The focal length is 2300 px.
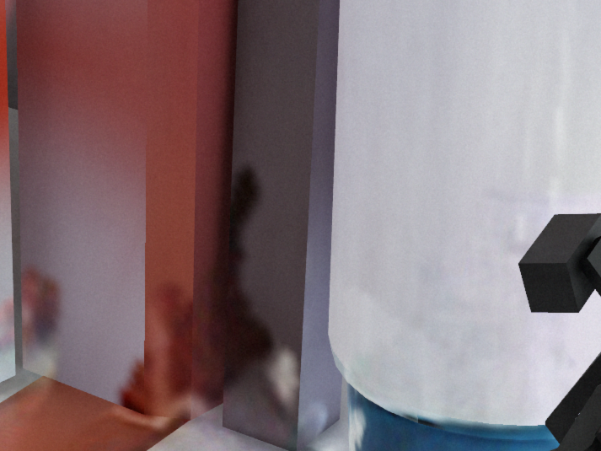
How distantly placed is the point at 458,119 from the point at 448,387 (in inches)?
8.56

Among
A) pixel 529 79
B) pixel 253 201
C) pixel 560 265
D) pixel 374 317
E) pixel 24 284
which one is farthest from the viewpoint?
pixel 24 284

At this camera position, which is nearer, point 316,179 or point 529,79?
point 529,79

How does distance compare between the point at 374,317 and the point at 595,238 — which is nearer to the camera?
the point at 595,238

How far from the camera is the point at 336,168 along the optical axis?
5.842 feet

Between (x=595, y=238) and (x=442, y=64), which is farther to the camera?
(x=442, y=64)

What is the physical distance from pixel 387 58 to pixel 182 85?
227mm

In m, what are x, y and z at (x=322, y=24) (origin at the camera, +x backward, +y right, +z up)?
(-1.789, 0.017, 0.156)

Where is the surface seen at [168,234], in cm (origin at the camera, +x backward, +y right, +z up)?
(-188.7, -10.9, -0.8)

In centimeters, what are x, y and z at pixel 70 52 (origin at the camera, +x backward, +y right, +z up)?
(-186.7, -18.7, 14.0)

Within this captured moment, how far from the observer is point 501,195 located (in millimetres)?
1655

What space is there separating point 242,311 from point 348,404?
118 mm

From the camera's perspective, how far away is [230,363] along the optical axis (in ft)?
6.329

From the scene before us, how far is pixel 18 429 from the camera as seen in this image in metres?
1.937

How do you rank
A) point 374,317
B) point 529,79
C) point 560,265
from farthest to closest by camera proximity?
point 374,317 → point 529,79 → point 560,265

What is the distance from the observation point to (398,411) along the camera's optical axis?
5.805 feet

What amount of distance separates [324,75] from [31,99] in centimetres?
26.3

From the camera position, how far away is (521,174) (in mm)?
1646

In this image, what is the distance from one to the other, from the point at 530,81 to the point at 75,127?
1.459 feet

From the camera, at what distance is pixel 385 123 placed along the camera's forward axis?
168.4 centimetres

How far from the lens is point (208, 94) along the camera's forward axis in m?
1.840

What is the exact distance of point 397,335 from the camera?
1741 millimetres

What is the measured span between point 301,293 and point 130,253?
0.151 meters
